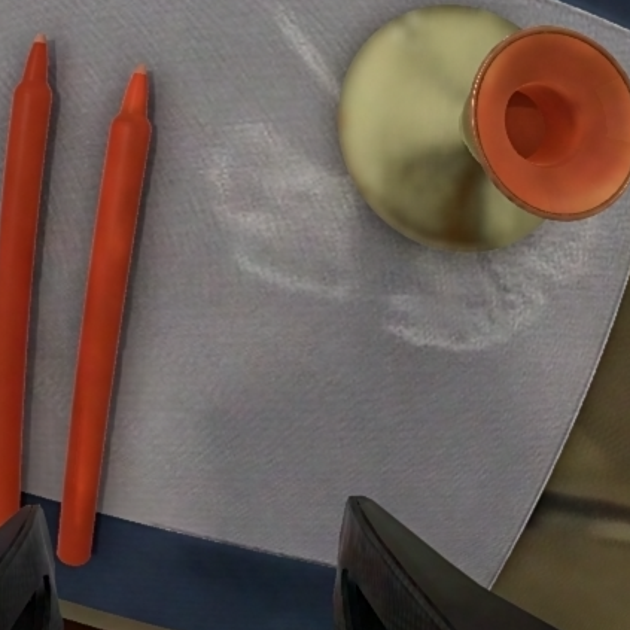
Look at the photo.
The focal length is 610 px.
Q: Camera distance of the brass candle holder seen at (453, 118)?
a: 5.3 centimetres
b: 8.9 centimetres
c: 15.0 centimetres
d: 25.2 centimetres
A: c
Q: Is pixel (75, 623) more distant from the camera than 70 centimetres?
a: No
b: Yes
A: a
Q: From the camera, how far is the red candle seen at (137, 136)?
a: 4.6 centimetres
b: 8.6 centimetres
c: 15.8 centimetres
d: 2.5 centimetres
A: c
